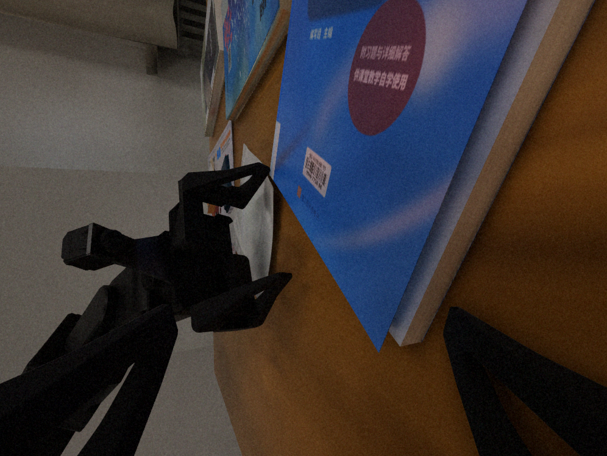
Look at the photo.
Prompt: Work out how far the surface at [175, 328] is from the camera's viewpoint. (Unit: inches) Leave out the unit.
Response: 4.4

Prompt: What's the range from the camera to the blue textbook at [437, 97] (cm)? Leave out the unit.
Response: 8.7

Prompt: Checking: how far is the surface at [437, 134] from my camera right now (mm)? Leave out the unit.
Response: 87

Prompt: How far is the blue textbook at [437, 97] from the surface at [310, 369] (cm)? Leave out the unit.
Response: 21.8

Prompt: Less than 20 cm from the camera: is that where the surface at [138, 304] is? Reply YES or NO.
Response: NO

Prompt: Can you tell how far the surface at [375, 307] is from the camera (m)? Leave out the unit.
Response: 0.118

